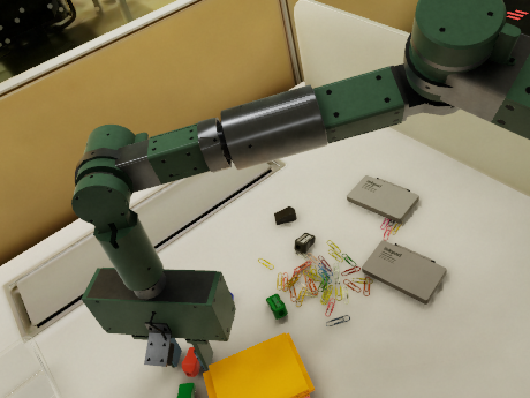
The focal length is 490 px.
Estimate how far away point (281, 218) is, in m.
0.78
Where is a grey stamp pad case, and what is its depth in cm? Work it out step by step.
Position in the image: (410, 272)
Edges: (372, 253), (438, 287)
Apparent size = sqrt((438 - 372)**2 + (287 - 253)**2) = 74 px
Real size ~ 9.8 cm
Distance = focal length * real size / apparent size = 490 * 9.8 / 74 = 64.9 cm
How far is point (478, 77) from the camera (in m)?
0.38
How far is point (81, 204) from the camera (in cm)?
44.9
